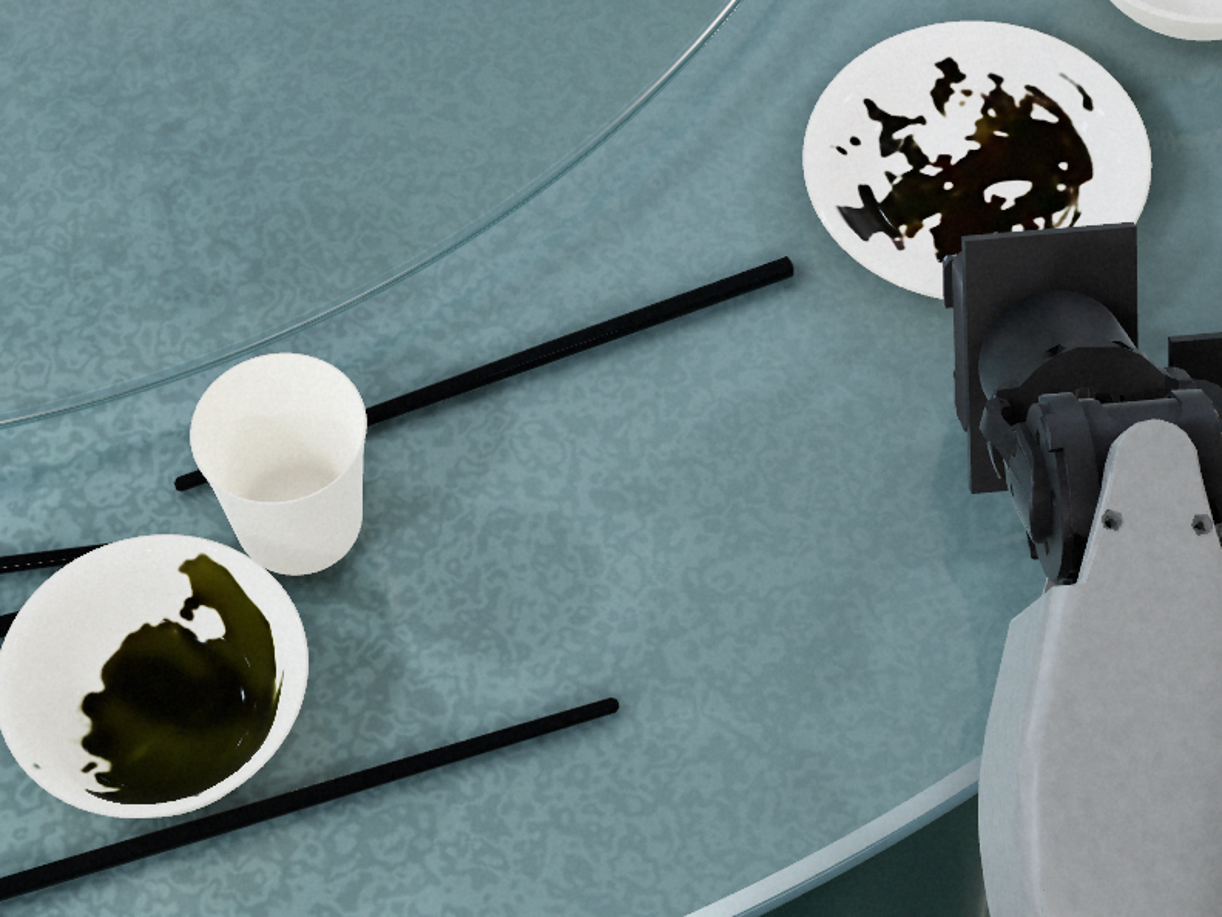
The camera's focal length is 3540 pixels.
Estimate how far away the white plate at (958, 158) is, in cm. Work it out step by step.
Physical size: about 14.2 cm
Edge pixels: (814, 207), (1121, 87)
Size in pixels = sqrt((1121 - 814)^2 + (207 - 87)^2) = 330 px
Depth = focal length * physical size / size in pixels = 3540 * 14.2 / 330 = 152.3 cm
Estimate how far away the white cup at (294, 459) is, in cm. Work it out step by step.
Physical size: about 8.6 cm
Edge pixels: (242, 363), (345, 552)
Size in pixels = sqrt((345 - 242)^2 + (552 - 363)^2) = 215 px
Depth = focal length * physical size / size in pixels = 3540 * 8.6 / 215 = 141.6 cm
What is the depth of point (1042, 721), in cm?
115.1
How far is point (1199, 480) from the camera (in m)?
1.173
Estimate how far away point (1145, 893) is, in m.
1.138
